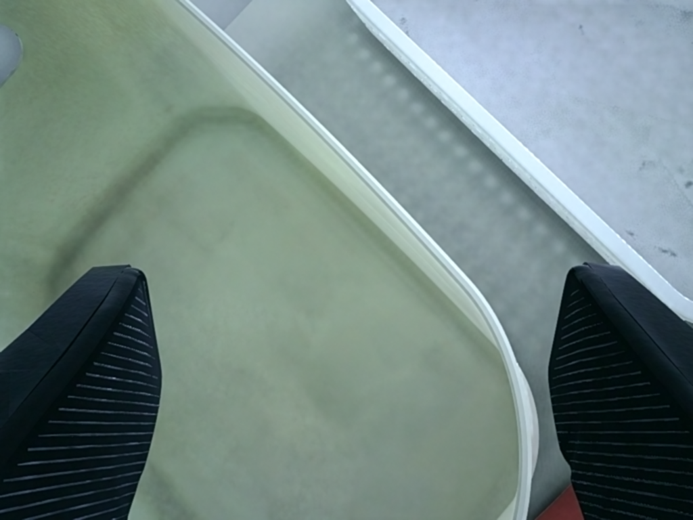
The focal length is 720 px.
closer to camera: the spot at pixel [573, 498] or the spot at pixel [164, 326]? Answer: the spot at pixel [573, 498]
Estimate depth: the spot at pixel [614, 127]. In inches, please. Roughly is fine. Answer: 11 inches
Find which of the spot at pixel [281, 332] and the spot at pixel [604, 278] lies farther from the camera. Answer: the spot at pixel [281, 332]
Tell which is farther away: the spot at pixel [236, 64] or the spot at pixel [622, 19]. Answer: the spot at pixel [622, 19]
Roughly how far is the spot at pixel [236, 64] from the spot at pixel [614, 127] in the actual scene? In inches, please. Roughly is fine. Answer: 6 inches
